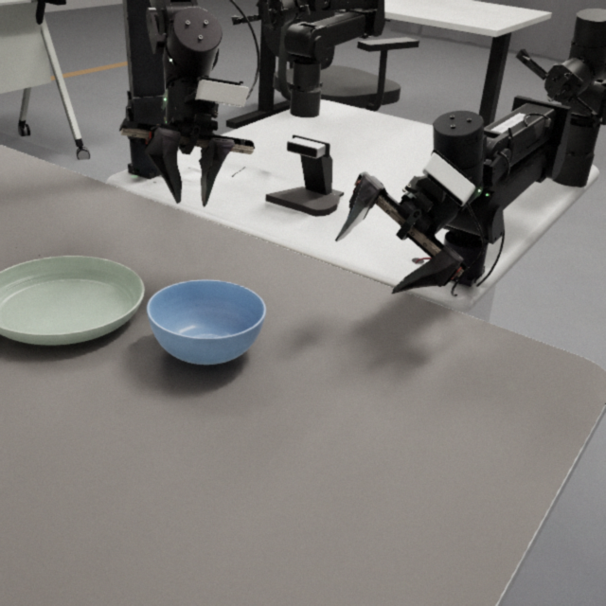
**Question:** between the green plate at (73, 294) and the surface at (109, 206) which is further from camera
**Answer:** the surface at (109, 206)

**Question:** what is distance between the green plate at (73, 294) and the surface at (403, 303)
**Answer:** 43 cm

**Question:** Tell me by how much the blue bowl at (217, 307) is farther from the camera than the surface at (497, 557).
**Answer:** 28 cm

